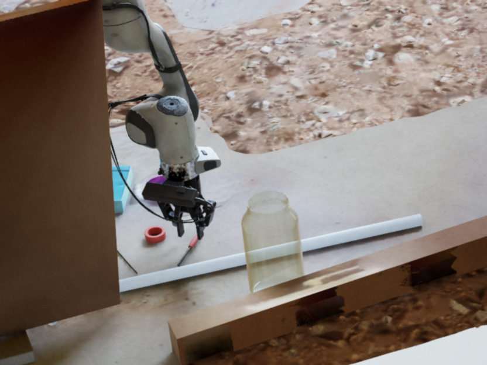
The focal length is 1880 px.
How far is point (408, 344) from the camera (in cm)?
390.7
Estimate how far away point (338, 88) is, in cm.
481.0
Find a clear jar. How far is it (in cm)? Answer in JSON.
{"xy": [259, 227], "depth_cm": 397.5}
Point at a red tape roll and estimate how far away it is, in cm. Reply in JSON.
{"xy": [160, 236], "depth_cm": 432.9}
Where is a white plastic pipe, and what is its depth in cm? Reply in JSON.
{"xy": [177, 272], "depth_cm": 418.9}
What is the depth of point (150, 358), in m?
3.981
